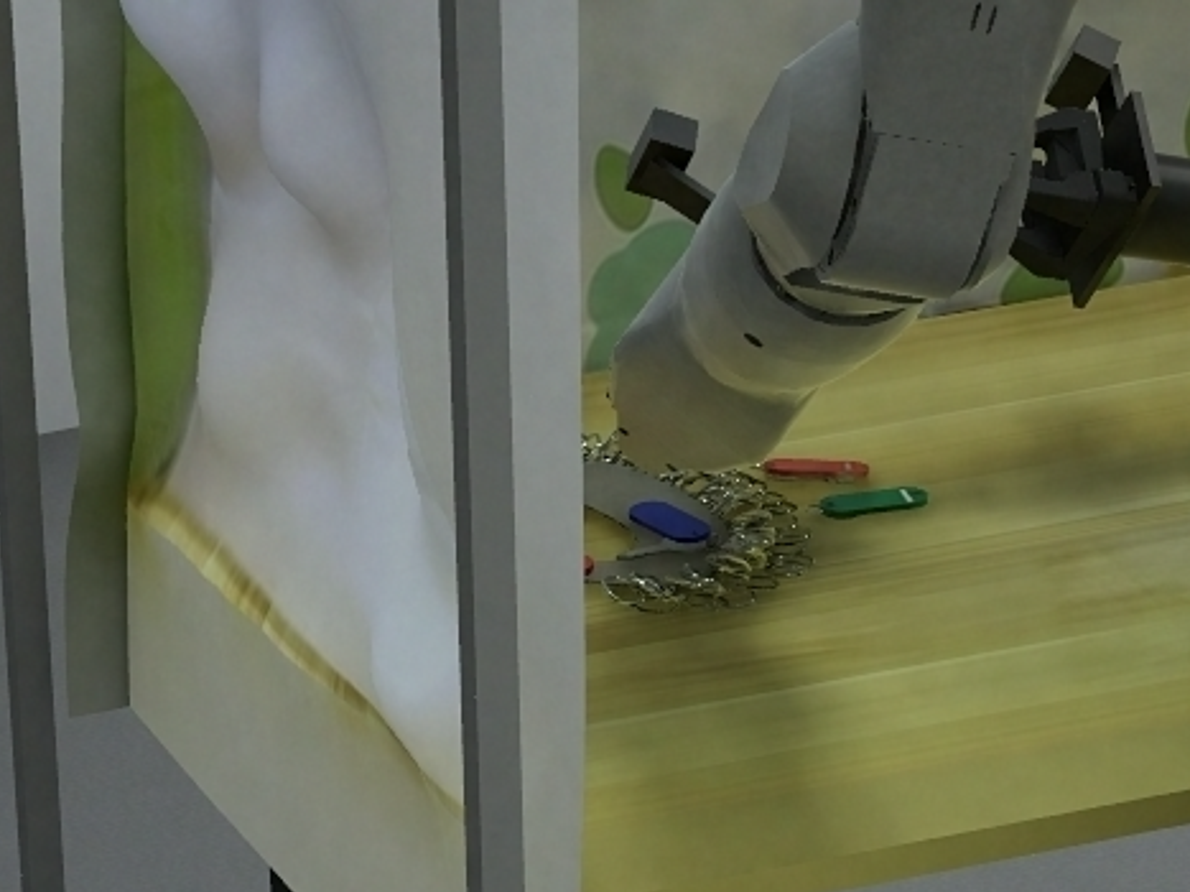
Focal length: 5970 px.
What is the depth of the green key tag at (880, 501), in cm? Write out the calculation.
Physical size ≈ 6.7 cm
Edge pixels: (805, 511), (929, 496)
Size in the image = √((929 - 805)² + (511 - 496)²) = 125 px
Depth = focal length × physical size / size in the image = 5970 × 6.7 / 125 = 320.0 cm
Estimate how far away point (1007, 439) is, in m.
3.236
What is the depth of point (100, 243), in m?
3.177
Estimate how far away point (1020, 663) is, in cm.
295.4
